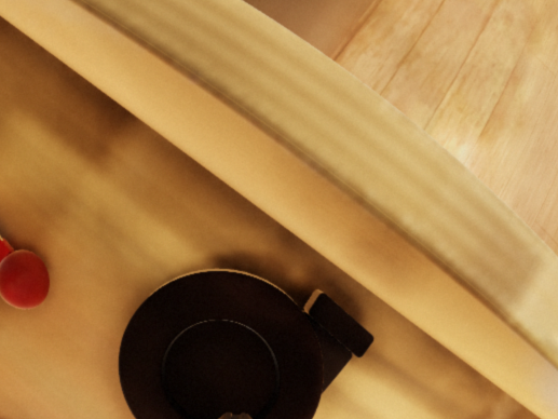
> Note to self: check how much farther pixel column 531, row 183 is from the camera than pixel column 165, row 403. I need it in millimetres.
approximately 862mm
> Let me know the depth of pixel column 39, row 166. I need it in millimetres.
approximately 123mm
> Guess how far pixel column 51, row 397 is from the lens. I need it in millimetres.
approximately 119mm
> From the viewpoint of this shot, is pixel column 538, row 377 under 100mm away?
yes
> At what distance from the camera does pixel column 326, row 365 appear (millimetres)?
approximately 123mm
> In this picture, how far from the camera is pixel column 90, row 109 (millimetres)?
approximately 126mm
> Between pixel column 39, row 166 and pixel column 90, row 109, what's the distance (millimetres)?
approximately 27mm
